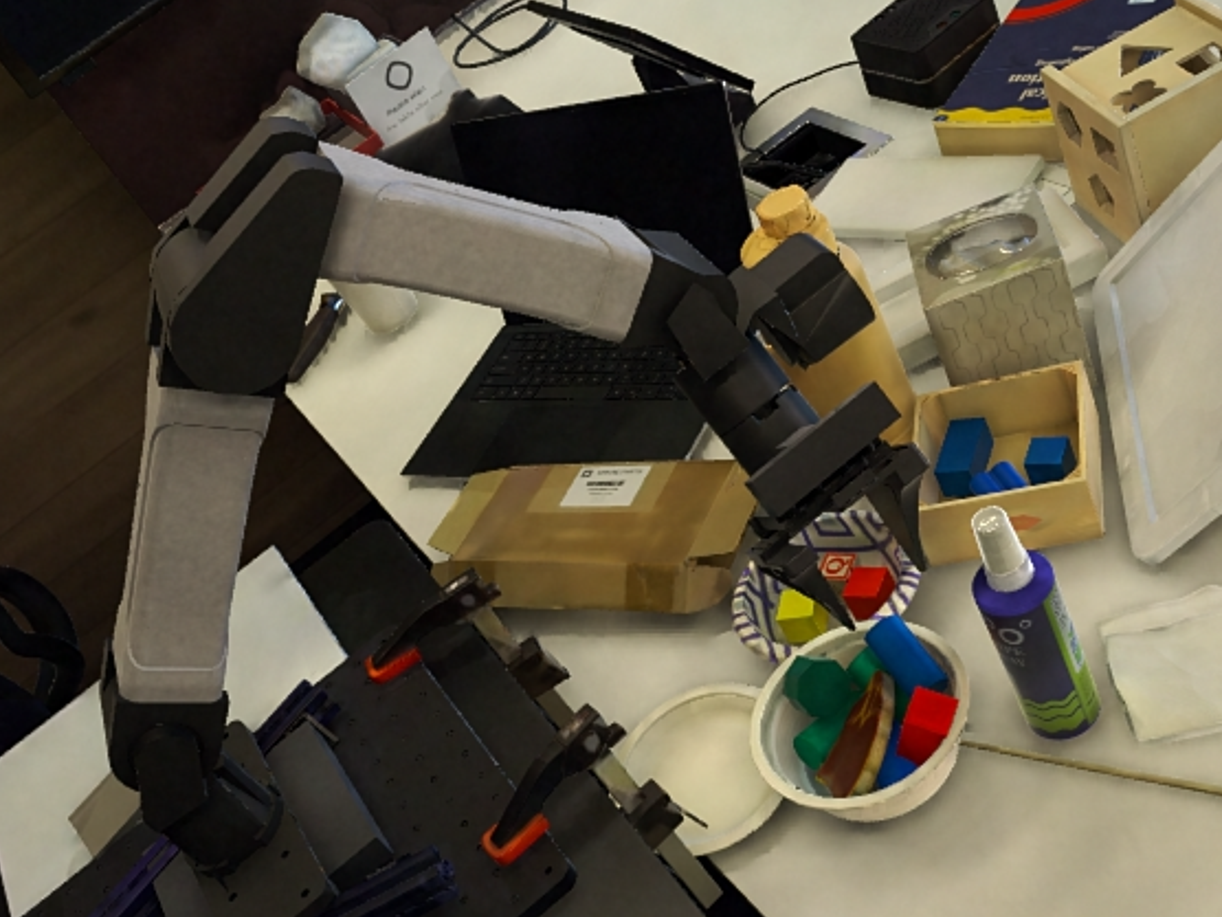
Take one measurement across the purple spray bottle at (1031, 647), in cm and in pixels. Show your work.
True size ~ 4.9 cm
Endpoints: (1001, 659), (1076, 631)
Apparent size = sqrt((1076 - 1001)**2 + (659 - 631)**2) = 80 px
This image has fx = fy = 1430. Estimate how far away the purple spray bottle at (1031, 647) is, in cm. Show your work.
Distance = focal length * true size / apparent size = 1430 * 4.9 / 80 = 87.6 cm
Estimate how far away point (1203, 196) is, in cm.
111.4
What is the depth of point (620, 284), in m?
0.78
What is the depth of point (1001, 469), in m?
1.07
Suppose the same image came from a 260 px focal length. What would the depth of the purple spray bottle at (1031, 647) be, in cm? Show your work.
Distance = focal length * true size / apparent size = 260 * 4.9 / 80 = 15.9 cm
